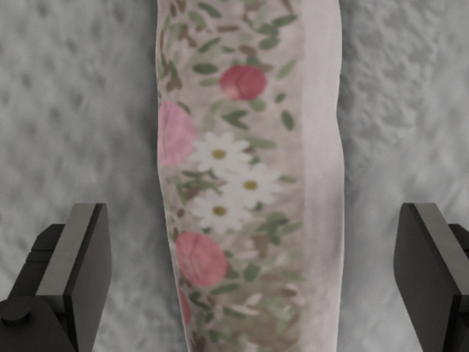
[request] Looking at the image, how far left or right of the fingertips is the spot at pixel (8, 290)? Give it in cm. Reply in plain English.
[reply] The lateral offset of the spot at pixel (8, 290) from the gripper fingertips is 6.8 cm left.
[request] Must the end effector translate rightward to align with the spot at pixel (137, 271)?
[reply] no
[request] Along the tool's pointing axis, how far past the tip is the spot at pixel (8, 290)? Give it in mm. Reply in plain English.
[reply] Moving straight along its axis, the tool tip reaches the level of the spot at pixel (8, 290) after 14 mm.
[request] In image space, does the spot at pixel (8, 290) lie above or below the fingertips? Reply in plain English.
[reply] The spot at pixel (8, 290) appears below the fingertips in the photo.
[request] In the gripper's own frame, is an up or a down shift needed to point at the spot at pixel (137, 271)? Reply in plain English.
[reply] For pointing at the spot at pixel (137, 271), the required vertical shift in the tool frame is down.
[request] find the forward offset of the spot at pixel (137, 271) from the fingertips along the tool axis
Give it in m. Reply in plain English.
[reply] Measured along the approach axis, the fingertips are short of the spot at pixel (137, 271) by 0.015 m.
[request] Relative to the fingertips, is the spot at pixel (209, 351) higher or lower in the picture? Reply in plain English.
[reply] The spot at pixel (209, 351) is lower in the picture.
